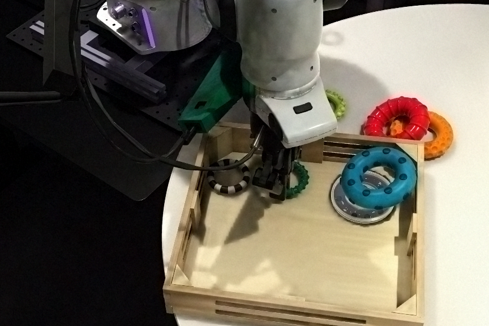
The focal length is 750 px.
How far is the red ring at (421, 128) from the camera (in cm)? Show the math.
Real span ≈ 8.8 cm
Opposite edges: (370, 114), (430, 120)
Span in the image = sqrt((430 - 370)^2 + (120 - 114)^2) = 60 px
Distance = focal length * real span / span in the image = 750 * 8.8 / 60 = 110.0 cm
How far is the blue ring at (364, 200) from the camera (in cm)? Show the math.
Real span ≈ 9.7 cm
Opposite edges: (345, 194), (412, 161)
Span in the image = sqrt((412 - 345)^2 + (194 - 161)^2) = 75 px
Distance = focal length * real span / span in the image = 750 * 9.7 / 75 = 97.0 cm
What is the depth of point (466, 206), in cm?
100.3
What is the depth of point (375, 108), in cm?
109.0
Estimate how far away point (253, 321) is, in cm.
89.9
